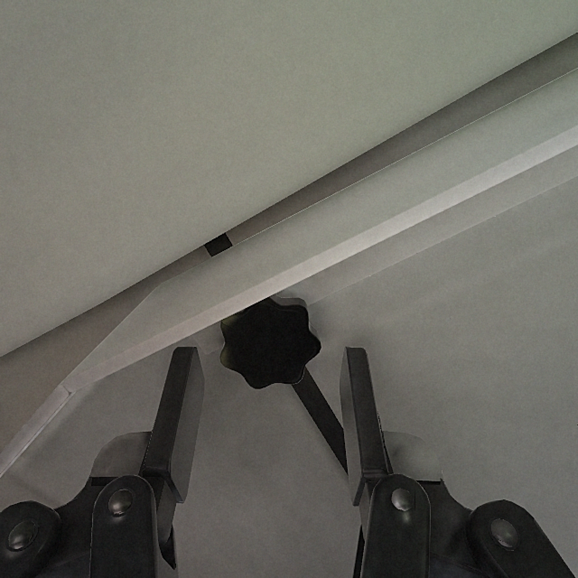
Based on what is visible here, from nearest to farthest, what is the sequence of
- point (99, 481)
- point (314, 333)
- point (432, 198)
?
point (432, 198)
point (99, 481)
point (314, 333)

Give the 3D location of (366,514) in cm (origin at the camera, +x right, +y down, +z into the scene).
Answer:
(1.8, 5.1, 9.0)

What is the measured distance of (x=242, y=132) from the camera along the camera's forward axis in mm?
104

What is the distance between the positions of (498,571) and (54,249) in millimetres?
129

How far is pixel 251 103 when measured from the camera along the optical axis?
0.10 metres

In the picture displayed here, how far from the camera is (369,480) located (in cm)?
8.9

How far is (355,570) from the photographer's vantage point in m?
0.09

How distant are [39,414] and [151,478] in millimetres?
28

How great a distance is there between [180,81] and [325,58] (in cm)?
3.7

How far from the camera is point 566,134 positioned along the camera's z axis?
6.2 centimetres

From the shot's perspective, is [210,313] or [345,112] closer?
[210,313]

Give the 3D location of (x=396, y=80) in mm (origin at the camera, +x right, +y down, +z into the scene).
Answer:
(27, -53, 100)

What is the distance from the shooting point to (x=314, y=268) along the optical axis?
0.224ft

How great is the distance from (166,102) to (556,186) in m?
0.12

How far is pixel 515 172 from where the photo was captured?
0.06 m

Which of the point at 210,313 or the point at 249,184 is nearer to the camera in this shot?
the point at 210,313

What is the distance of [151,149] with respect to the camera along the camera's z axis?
4.13 inches
